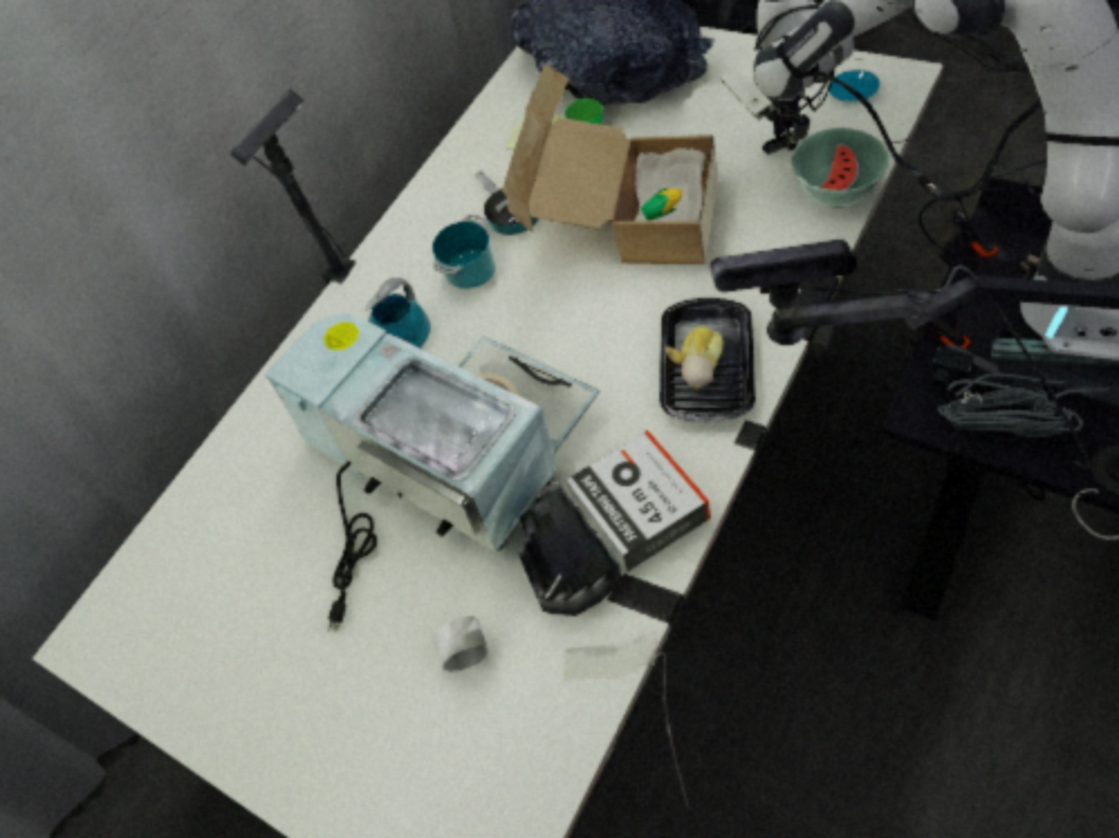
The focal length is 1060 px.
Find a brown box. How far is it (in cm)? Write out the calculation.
Pixel: (557, 189)
Endpoints: (518, 141), (712, 209)
Size in pixels = √((712 - 518)² + (209 - 141)²) = 206 px
Physical size ≈ 38.6 cm
Distance from the camera = focal length · physical size / size in pixels = 1060 · 38.6 / 206 = 198.6 cm
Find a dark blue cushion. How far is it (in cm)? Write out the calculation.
Pixel: (642, 32)
Endpoints: (515, 43), (712, 43)
Size in pixels = 712 - 515 = 197 px
Physical size ≈ 42.3 cm
Distance from the camera = focal length · physical size / size in pixels = 1060 · 42.3 / 197 = 227.6 cm
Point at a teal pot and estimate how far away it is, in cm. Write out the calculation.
Pixel: (460, 252)
Endpoints: (464, 220), (464, 288)
Size in pixels = 288 - 220 = 68 px
Physical size ≈ 13.7 cm
Distance from the camera = focal length · physical size / size in pixels = 1060 · 13.7 / 68 = 213.6 cm
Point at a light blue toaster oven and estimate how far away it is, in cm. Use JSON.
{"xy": [501, 494], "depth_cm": 159.3}
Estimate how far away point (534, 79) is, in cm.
242.2
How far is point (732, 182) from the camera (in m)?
2.074
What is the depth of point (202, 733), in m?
1.610
